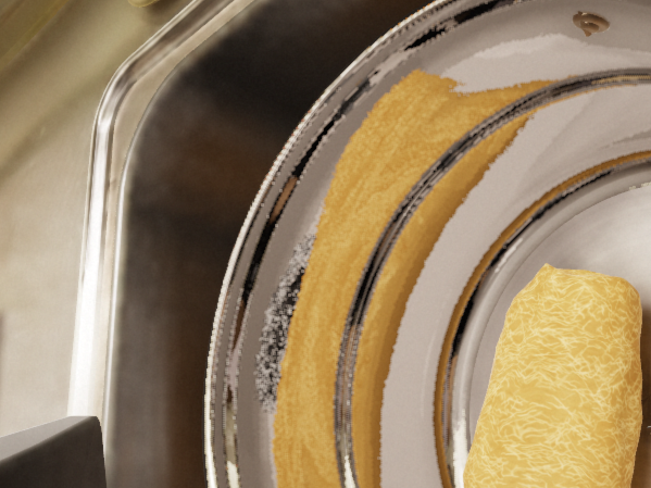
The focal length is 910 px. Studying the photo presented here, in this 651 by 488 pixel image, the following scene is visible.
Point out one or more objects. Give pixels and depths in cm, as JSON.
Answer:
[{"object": "yellow scrubber", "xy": [550, 354], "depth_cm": 42.8}]

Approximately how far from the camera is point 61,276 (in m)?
0.488

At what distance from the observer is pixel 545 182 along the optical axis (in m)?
0.492

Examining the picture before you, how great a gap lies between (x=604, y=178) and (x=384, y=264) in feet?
0.408

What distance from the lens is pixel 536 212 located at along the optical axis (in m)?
0.504

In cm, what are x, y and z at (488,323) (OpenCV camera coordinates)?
(9.2, 4.5, 51.5)

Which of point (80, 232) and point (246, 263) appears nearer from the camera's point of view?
point (246, 263)

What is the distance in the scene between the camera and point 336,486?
45.5 cm

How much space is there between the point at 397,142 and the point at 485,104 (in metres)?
0.047

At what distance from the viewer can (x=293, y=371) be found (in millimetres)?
464

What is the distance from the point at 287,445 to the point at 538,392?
123 millimetres

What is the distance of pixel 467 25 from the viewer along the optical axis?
0.389 meters

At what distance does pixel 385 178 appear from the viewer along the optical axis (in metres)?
0.468

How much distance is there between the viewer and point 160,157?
486mm

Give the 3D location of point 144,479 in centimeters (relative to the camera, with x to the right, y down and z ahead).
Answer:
(-8.4, 10.9, 42.2)

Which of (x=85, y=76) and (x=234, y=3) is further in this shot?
(x=85, y=76)

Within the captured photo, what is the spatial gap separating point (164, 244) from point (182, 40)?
4.14 inches
